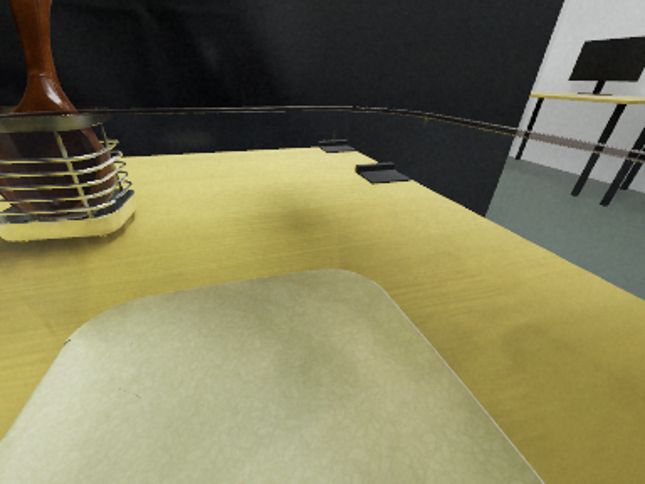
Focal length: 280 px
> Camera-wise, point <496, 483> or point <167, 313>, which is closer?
point <496, 483>
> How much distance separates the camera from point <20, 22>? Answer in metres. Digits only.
0.211
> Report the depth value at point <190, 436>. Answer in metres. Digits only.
0.081
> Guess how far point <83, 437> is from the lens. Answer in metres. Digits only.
0.079
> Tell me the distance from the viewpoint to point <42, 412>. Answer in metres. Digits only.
0.084
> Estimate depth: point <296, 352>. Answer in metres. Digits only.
0.110
